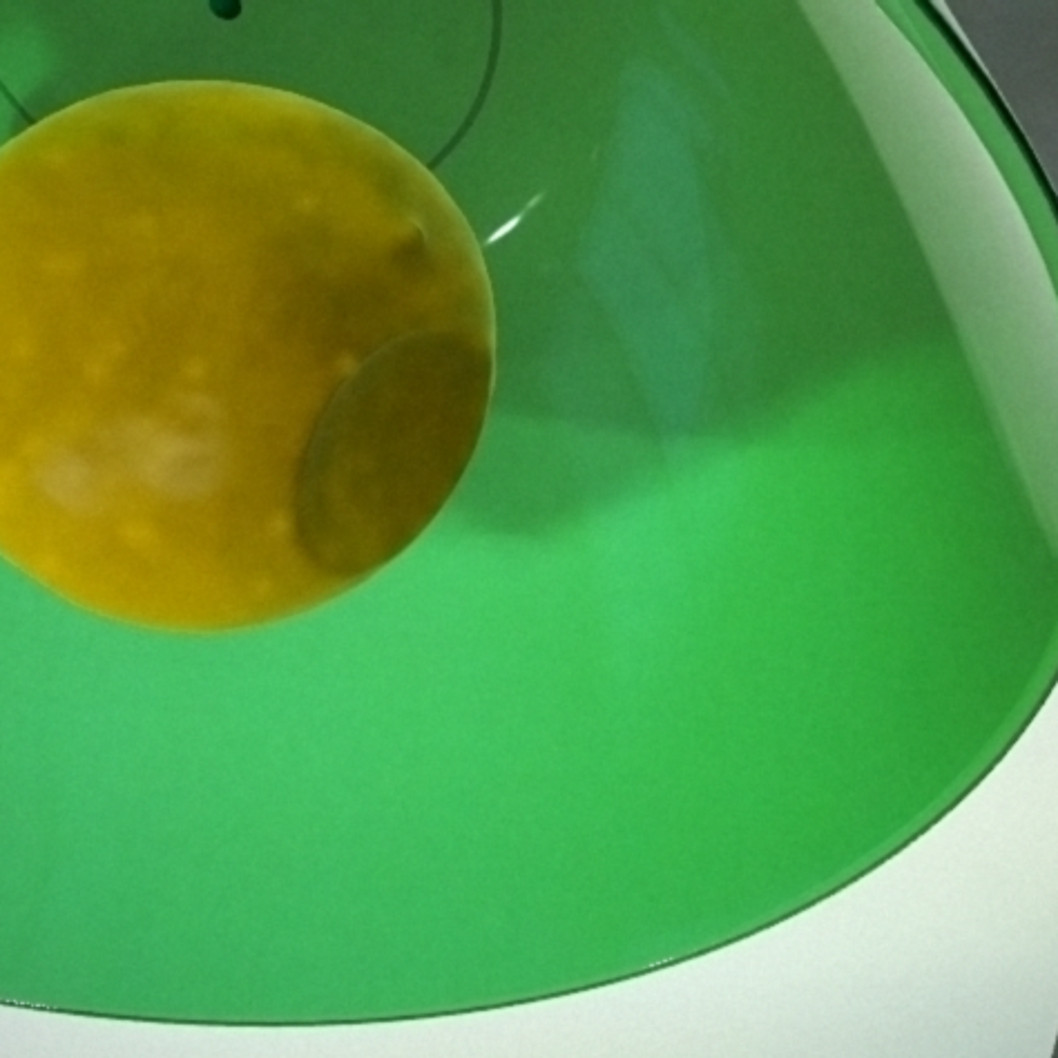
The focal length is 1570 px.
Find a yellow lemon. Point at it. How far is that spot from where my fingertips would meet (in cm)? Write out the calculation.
Where the fingertips would meet: pixel (492, 955), depth: about 10.0 cm
Yellow lemon: pixel (233, 398), depth: about 14.5 cm
Ahead = object depth - fingertip depth = 14.5 - 10.0 = 4.5 cm
Right of the fingertips: about -2.6 cm
Down from the fingertips: about -3.9 cm
Straight-line distance = sqrt(ahead^2 + right^2 + down^2) = sqrt(4.5^2 + (-2.6)^2 + (-3.9)^2) = 6.5 cm
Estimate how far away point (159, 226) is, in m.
0.145
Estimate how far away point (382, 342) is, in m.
0.150
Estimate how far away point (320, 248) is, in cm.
14.8
